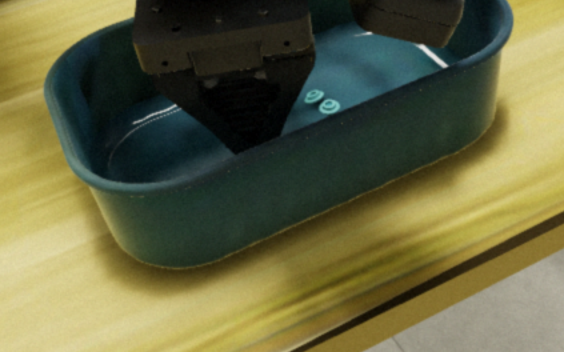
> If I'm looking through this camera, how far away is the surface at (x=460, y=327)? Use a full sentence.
The surface at (x=460, y=327) is at a depth of 111.0 centimetres.
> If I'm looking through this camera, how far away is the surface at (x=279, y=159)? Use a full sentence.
The surface at (x=279, y=159) is at a depth of 29.2 centimetres.
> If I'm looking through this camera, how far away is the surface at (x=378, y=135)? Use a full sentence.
The surface at (x=378, y=135) is at a depth of 31.0 centimetres.
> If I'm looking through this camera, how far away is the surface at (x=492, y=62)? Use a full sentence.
The surface at (x=492, y=62) is at a depth of 31.9 centimetres.
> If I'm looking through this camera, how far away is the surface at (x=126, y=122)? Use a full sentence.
The surface at (x=126, y=122) is at a depth of 39.6 centimetres.
